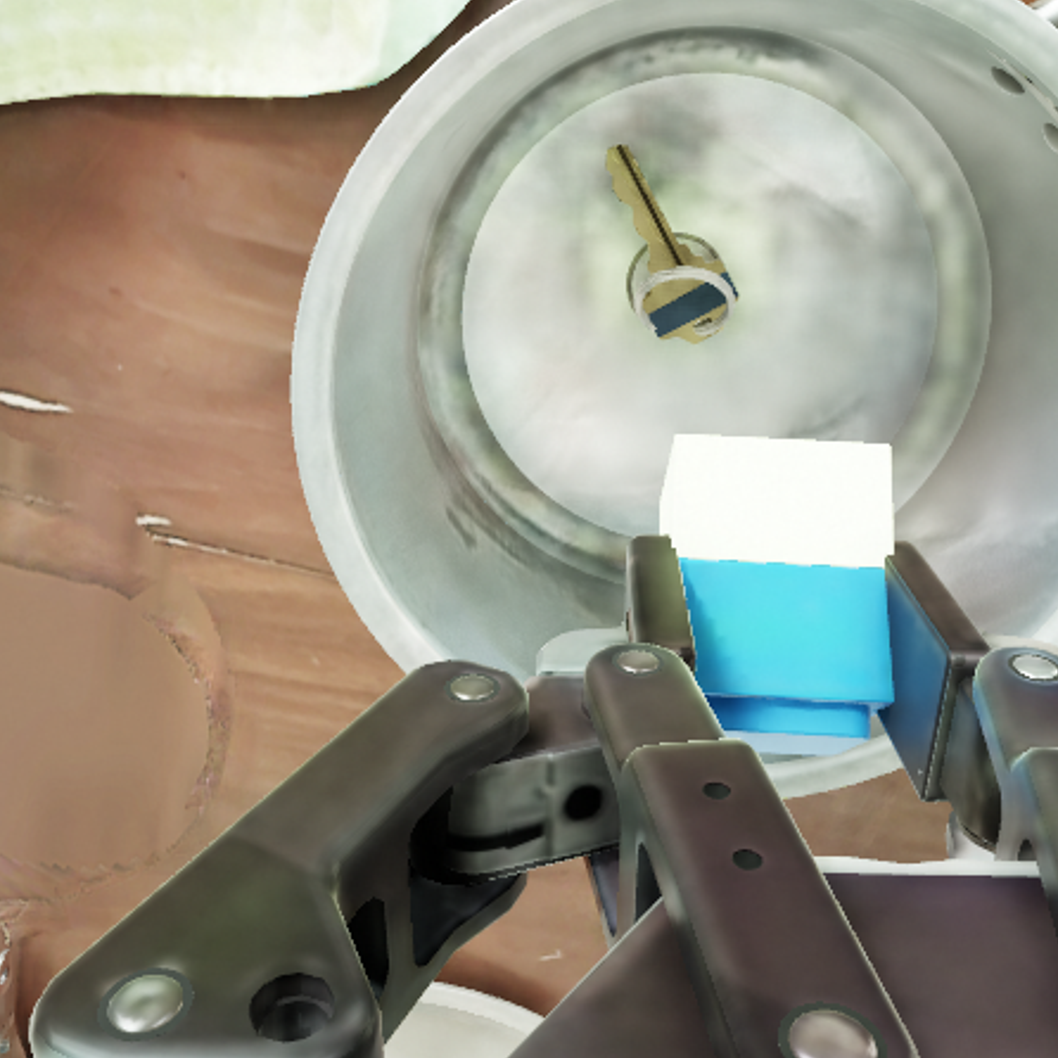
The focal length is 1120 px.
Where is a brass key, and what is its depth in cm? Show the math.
Pixel: (691, 285)
Opposite edges: (609, 149), (704, 338)
Size in pixels = sqrt((704 - 609)^2 + (338 - 149)^2) = 212 px
Actual size ≈ 4.7 cm
Depth = focal length * actual size / size in pixels = 1120 * 4.7 / 212 = 24.8 cm
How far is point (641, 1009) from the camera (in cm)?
8.3
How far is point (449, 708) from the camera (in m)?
0.116
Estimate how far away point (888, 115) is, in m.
0.244
